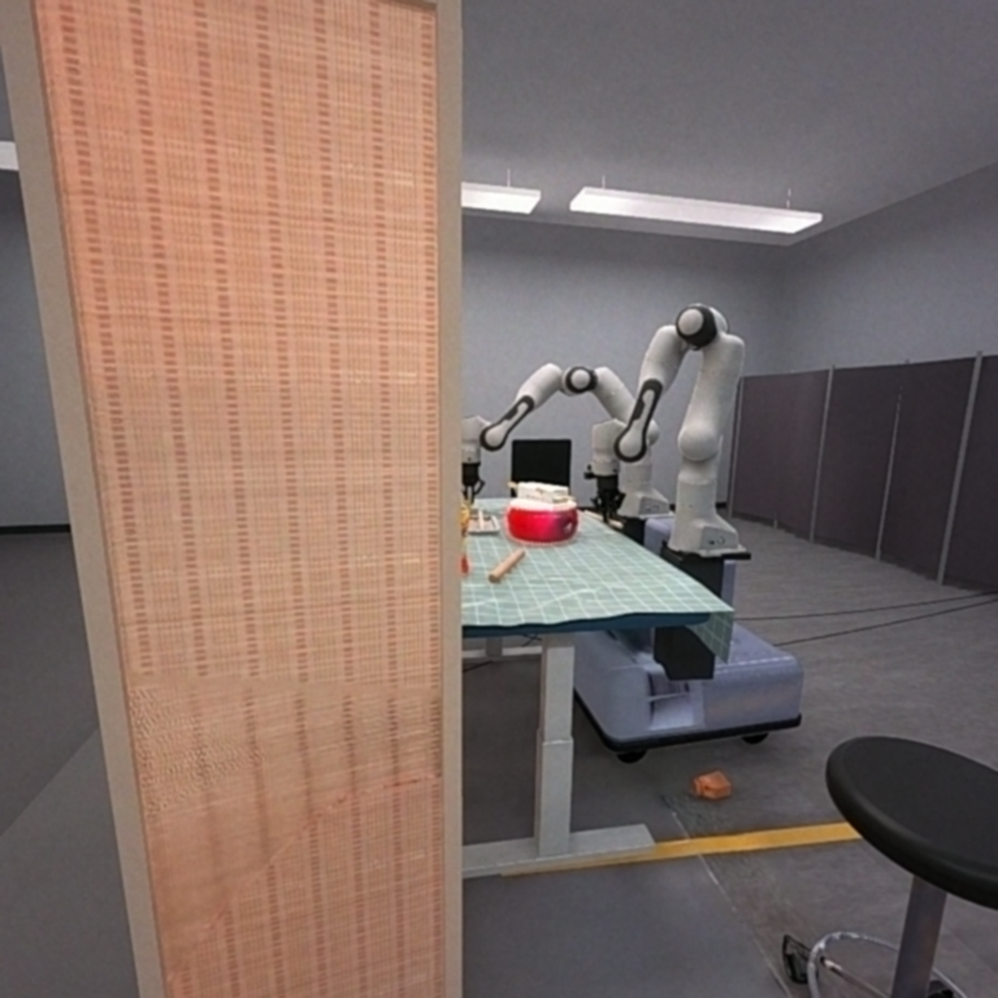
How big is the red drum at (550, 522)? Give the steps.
Actual size ≈ 23.2 cm
Edge pixels: (506, 522), (578, 522)
Size in pixels = 578 - 506 = 72 px
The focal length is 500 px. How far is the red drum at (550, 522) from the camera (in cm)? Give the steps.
Distance from the camera = focal length × actual size / size in pixels = 500 × 23.2 / 72 = 161.1 cm
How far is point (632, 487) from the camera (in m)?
1.977
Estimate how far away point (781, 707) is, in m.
1.679
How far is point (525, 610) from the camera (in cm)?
108.3
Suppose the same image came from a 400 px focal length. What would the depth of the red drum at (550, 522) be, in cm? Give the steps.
Distance from the camera = focal length × actual size / size in pixels = 400 × 23.2 / 72 = 128.9 cm
